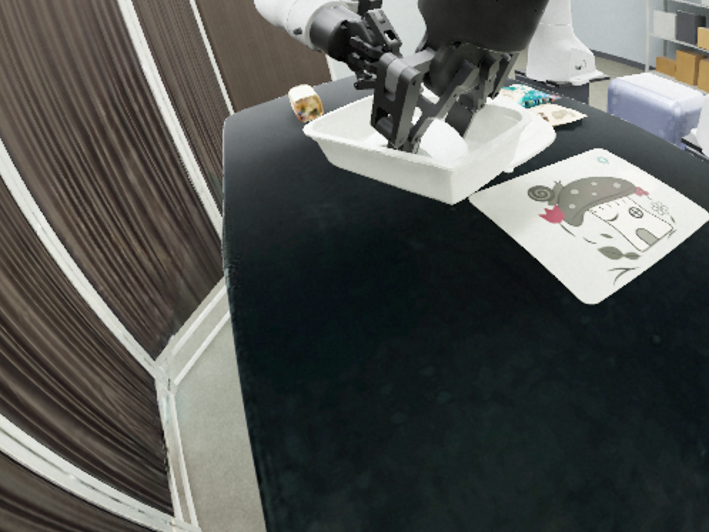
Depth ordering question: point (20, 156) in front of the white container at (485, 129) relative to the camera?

No

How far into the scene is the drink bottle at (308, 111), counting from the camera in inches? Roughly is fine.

About 30 inches

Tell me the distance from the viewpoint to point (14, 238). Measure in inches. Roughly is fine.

About 23 inches

